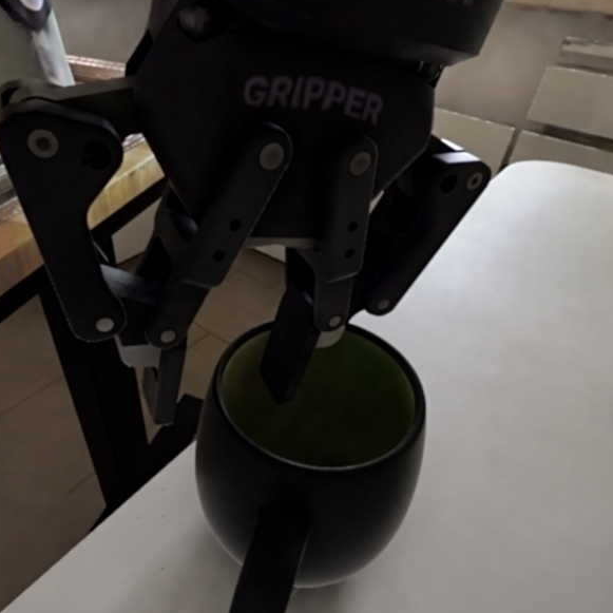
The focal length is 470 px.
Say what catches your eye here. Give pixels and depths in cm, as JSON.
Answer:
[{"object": "dark green mug", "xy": [274, 496], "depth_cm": 16.7}]

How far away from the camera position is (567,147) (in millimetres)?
1104

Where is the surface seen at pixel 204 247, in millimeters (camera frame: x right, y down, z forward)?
(-26, -14, 115)

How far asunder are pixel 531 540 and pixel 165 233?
0.264 meters

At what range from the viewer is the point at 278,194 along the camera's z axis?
0.125 m

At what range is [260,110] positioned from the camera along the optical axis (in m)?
0.109

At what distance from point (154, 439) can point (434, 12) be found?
1.035 meters

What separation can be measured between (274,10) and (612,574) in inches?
12.30

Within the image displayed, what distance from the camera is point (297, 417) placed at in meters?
0.279

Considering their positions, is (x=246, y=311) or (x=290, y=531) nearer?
(x=290, y=531)

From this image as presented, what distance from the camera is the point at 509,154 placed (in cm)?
118.2

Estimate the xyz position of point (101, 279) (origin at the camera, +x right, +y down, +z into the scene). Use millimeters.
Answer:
(-51, -6, 110)

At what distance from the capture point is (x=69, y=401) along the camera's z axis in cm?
119.4

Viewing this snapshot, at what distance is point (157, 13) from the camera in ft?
0.320

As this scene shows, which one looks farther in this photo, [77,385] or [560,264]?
[77,385]

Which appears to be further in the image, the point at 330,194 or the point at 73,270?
the point at 330,194

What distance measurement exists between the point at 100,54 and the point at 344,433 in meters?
1.402

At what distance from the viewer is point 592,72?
3.399 ft
